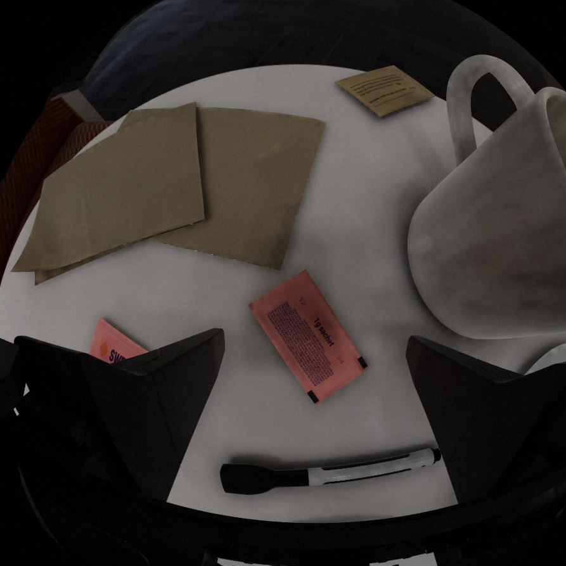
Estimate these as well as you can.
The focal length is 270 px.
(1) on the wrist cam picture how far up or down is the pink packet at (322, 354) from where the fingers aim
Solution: About 0.6 in down.
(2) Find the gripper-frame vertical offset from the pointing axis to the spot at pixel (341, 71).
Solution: The up/down move of the end effector in its own frame that lines it up with the spot at pixel (341, 71) is 6.9 in up.
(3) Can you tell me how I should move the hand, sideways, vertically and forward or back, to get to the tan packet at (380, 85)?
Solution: 2.1 in to the right, 6.2 in up and 3.8 in forward in the gripper frame.
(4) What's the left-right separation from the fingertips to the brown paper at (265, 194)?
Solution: For the brown paper at (265, 194): 1.1 in to the left.
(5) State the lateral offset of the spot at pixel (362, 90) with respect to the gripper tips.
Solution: Roughly 1.5 in to the right.
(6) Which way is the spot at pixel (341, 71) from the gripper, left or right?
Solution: My answer: right.
